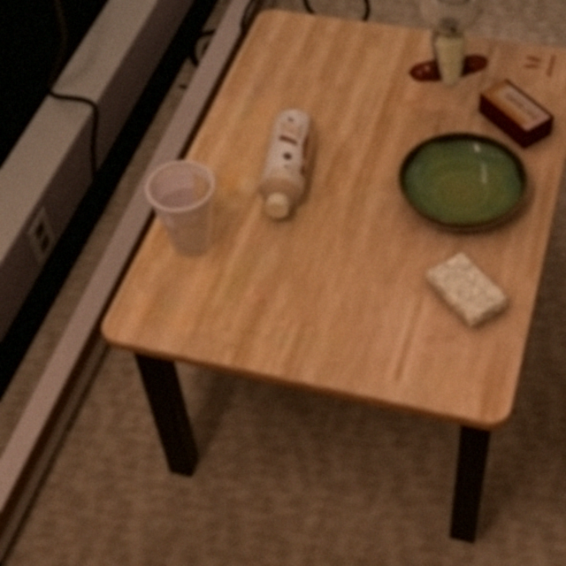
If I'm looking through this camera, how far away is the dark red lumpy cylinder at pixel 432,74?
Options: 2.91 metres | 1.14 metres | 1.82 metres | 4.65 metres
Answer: 1.82 metres
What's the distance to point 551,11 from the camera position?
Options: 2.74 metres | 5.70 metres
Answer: 2.74 metres
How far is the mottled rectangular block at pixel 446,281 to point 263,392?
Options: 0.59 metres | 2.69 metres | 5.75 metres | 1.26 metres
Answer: 0.59 metres
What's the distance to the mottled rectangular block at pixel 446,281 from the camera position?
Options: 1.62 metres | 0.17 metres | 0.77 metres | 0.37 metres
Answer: 1.62 metres
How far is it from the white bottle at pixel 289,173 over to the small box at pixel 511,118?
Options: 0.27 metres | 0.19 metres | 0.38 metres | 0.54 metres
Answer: 0.38 metres
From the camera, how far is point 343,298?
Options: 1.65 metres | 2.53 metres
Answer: 1.65 metres
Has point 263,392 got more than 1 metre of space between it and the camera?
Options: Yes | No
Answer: Yes
